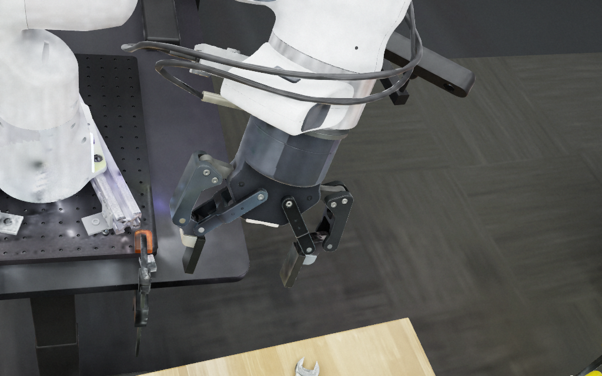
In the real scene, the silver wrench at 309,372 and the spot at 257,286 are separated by 1.0 m, point to point.
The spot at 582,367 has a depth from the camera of 2.0 m.
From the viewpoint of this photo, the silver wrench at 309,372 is 0.9 m away.
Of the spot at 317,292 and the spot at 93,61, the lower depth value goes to the spot at 93,61.
